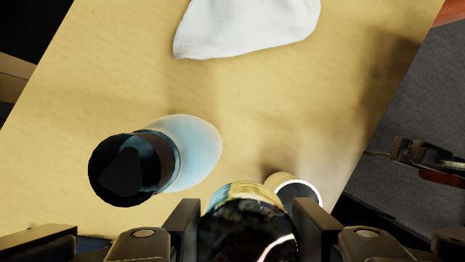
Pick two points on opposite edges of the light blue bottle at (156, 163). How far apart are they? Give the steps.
True size ≈ 4.5 cm
Edge pixels: (144, 126), (166, 192)
Apparent size = √((166 − 144)² + (192 − 126)²) = 70 px
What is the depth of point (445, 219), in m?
1.151
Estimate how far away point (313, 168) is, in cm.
38.7
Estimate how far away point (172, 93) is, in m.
0.383
